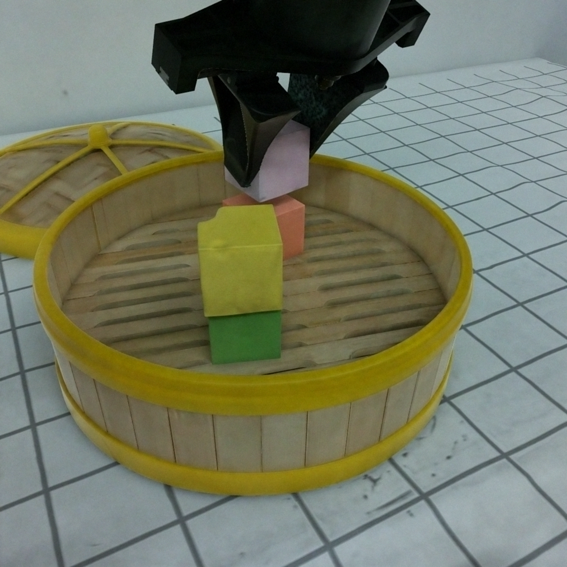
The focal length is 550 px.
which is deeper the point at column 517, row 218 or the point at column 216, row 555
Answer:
The point at column 517, row 218
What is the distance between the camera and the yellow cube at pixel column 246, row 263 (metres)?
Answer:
0.228 meters
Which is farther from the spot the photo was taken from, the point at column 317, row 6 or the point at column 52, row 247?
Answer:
The point at column 52, row 247
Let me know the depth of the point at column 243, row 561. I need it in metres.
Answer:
0.213 meters
